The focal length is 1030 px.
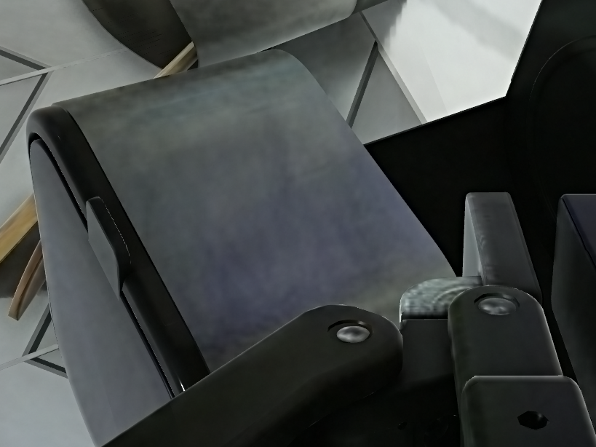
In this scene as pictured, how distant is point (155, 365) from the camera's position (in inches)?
9.97

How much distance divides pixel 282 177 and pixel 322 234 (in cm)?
2.2

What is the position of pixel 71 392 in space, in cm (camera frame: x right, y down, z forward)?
(-10.5, 7.9, 49.2)

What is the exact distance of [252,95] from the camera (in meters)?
0.30

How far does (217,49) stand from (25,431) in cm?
20.1

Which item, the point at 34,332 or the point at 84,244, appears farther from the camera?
the point at 34,332

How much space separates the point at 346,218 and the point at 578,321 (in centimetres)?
12.9

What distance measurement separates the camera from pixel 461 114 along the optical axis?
1.423 feet

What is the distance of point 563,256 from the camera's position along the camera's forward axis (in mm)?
162

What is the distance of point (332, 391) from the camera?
11.4 centimetres

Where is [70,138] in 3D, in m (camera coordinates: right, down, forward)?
(-0.061, -0.023, 0.282)

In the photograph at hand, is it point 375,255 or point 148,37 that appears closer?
point 375,255

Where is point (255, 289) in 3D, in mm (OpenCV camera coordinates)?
(-11, 16, 259)

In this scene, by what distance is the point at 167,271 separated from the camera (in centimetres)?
25.9

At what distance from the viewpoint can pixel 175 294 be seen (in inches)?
10.04

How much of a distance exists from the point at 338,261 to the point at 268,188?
0.097ft

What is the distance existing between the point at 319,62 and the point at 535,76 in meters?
0.21

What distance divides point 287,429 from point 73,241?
19.6 centimetres

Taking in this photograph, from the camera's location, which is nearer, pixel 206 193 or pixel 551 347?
pixel 551 347

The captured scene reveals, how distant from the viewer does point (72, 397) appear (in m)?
0.49

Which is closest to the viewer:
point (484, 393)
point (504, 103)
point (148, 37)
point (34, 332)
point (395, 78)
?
point (484, 393)

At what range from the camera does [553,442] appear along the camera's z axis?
94mm

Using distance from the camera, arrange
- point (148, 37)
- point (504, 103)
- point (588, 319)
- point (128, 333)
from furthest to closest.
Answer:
point (148, 37) → point (504, 103) → point (128, 333) → point (588, 319)
